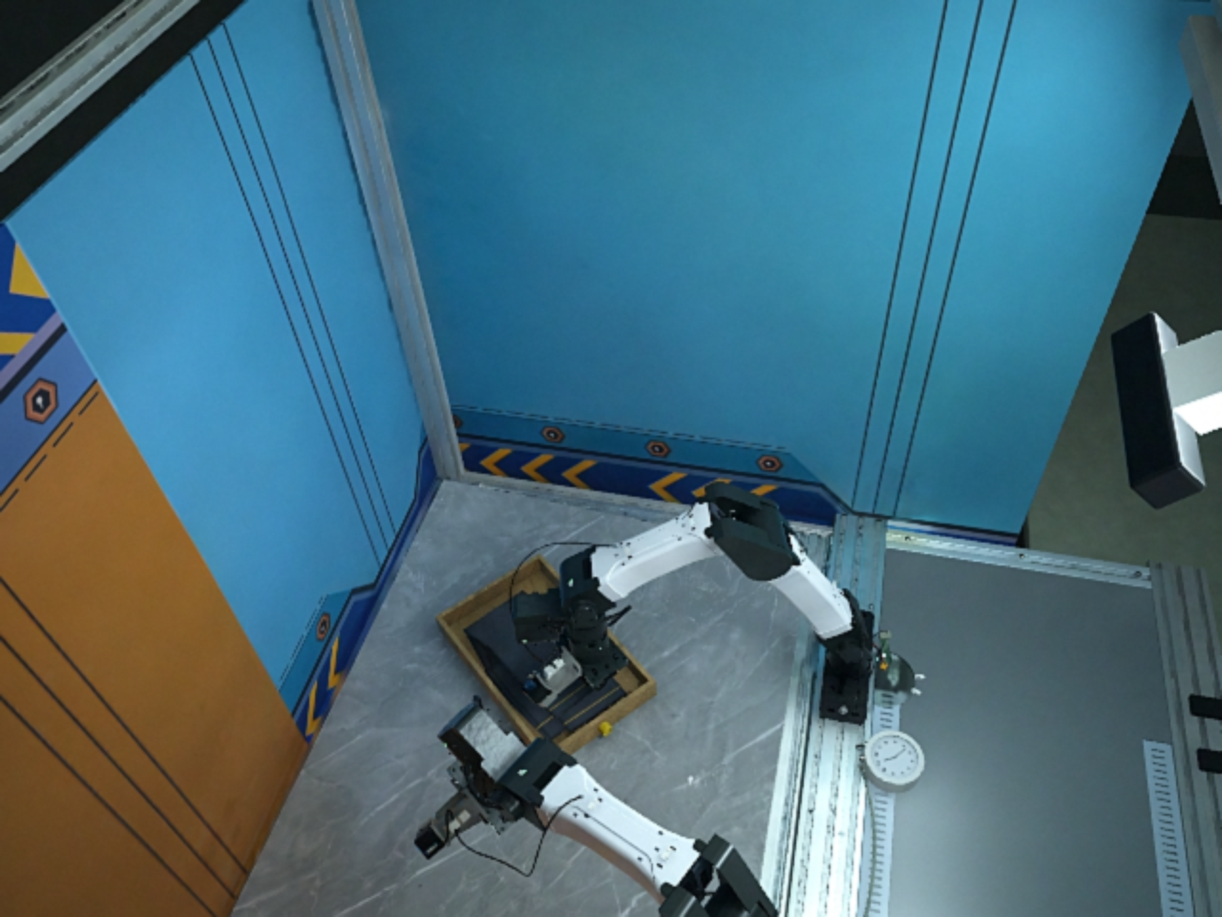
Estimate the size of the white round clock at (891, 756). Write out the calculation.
True size ≈ 8.9 cm
Endpoints: (891, 729), (891, 792)
Size in the image = 792 - 729 = 63 px
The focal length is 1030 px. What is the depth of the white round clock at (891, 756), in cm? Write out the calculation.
Distance from the camera = focal length × true size / size in the image = 1030 × 8.9 / 63 = 145.5 cm
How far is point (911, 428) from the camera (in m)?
1.645
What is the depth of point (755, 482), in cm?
182.6
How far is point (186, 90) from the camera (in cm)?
110.6
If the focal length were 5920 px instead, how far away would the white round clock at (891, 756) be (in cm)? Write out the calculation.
Distance from the camera = focal length × true size / size in the image = 5920 × 8.9 / 63 = 836.3 cm
